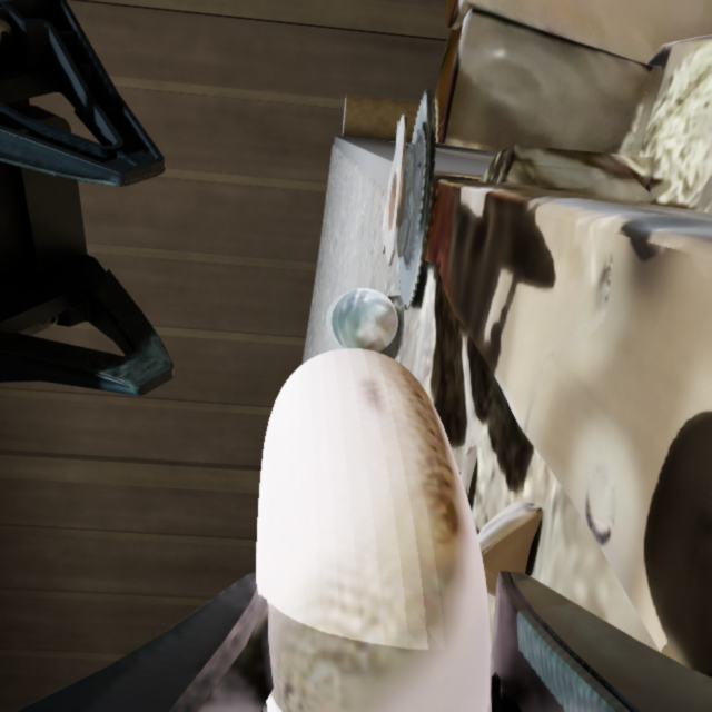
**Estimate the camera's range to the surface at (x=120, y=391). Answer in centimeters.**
The surface at (x=120, y=391) sits about 22.4 cm away.

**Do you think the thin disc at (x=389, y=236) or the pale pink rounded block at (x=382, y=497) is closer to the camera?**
The nearer one is the pale pink rounded block.

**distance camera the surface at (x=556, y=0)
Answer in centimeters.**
Somewhere near 52.9 cm.

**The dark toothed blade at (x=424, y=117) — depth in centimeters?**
Maybe 62.4 cm.

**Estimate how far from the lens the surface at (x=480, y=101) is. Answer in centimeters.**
Roughly 53.0 cm.

